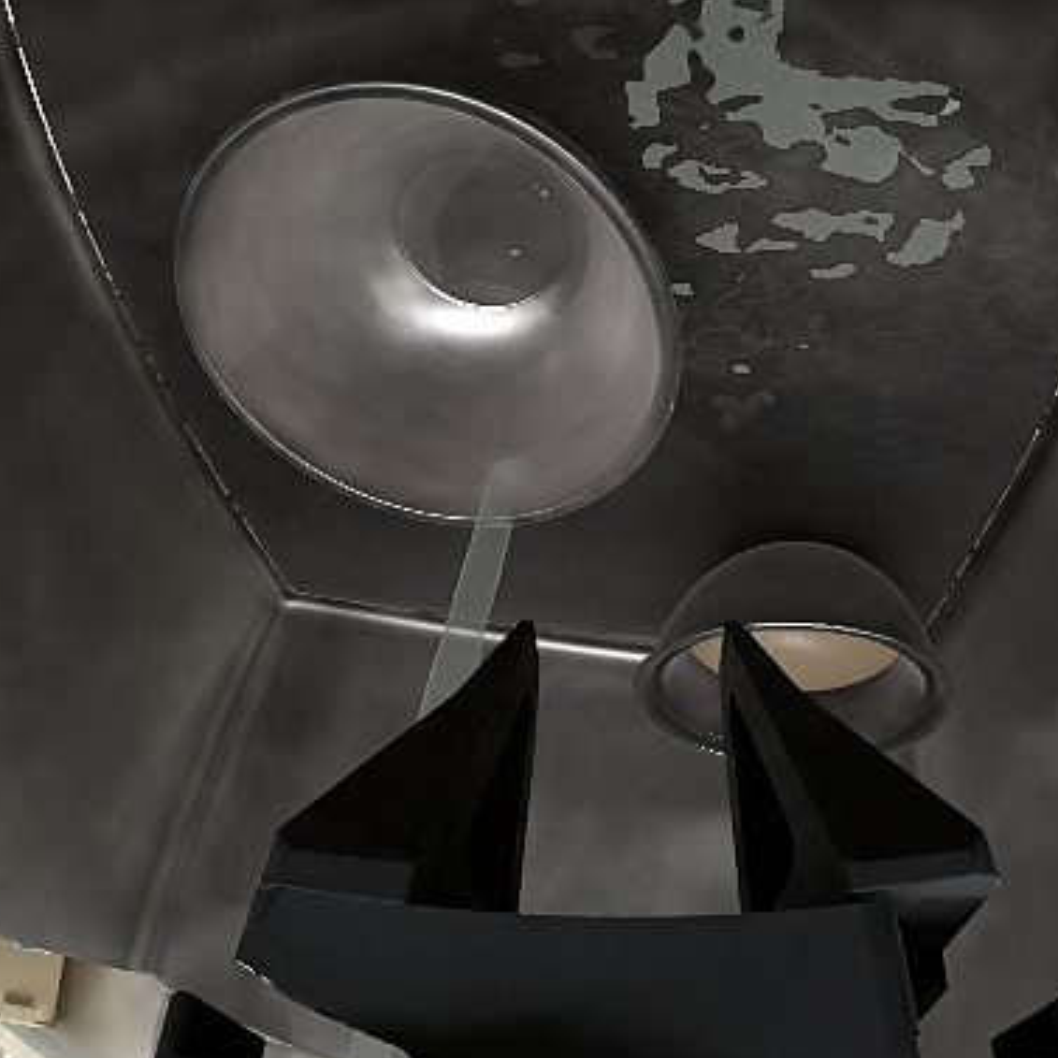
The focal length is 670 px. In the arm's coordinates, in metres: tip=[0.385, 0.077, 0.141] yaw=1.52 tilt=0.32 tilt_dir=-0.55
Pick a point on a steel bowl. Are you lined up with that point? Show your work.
Steel bowl: at (818, 571)
Going straight down, the gripper lands at: (676, 381)
Error right in the picture ≈ 0.068 m
Error up in the picture ≈ -0.119 m
Picture right, in the arm's axes = (cos(yaw), sin(yaw)) = (cos(1.52), sin(1.52)) = (0.051, 0.999)
Picture up, in the arm's axes = (-sin(yaw), cos(yaw)) = (-0.999, 0.051)
Move = error right · picture right + error up · picture up = 0.068 · (0.051, 0.999) + (-0.119) · (-0.999, 0.051) = (0.122, 0.062) m
New position = tip + move = (0.385, 0.077) + (0.122, 0.062) = (0.507, 0.139) m
Length of the move = √(0.122² + 0.062²) = 0.137 m
Lined up (within 0.02 m)? 0.137 ≥ 0.02, so no
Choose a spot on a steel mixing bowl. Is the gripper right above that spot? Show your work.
Steel mixing bowl: at (338, 273)
Going straight down, the gripper lands at: (676, 381)
Error right in the picture ≈ -0.146 m
Error up in the picture ≈ 0.000 m
Picture right, in the arm's axes = (cos(yaw), sin(yaw)) = (cos(1.52), sin(1.52)) = (0.051, 0.999)
Picture up, in the arm's axes = (-sin(yaw), cos(yaw)) = (-0.999, 0.051)
Move = error right · picture right + error up · picture up = -0.146 · (0.051, 0.999) + 0.000 · (-0.999, 0.051) = (-0.007, -0.146) m
New position = tip + move = (0.385, 0.077) + (-0.007, -0.146) = (0.378, -0.069) m
Length of the move = √((-0.007)² + (-0.146)²) = 0.146 m
Lined up (within 0.02 m)? 0.146 ≥ 0.02, so no
